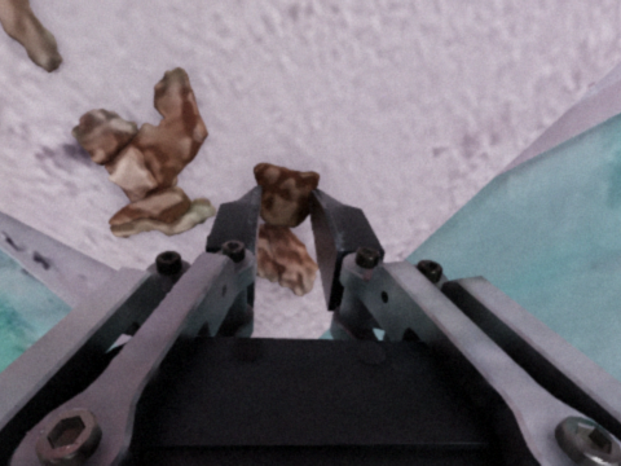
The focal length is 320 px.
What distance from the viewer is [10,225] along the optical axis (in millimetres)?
156

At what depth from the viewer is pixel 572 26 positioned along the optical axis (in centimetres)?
13.5

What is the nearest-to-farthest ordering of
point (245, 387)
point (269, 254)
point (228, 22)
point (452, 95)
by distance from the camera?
point (245, 387), point (228, 22), point (452, 95), point (269, 254)

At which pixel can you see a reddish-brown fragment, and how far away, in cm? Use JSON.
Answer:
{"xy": [277, 201], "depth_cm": 13.5}

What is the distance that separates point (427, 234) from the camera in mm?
176

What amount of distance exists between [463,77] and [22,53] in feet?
0.576

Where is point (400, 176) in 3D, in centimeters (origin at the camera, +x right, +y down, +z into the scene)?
(4.2, -2.7, 15.8)

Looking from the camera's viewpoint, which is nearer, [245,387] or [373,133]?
[245,387]

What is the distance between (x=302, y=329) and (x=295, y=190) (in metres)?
0.102

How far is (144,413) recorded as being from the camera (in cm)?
3.6

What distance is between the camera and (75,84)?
12.3 cm

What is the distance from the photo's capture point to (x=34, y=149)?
0.133m

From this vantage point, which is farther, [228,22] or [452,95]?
[452,95]

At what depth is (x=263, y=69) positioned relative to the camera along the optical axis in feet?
0.423

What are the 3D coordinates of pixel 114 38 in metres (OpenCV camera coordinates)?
(-0.075, -0.075, 0.118)

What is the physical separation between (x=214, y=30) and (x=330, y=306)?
110 mm

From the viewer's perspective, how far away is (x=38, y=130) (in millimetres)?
130

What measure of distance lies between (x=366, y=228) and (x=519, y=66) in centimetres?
10.5
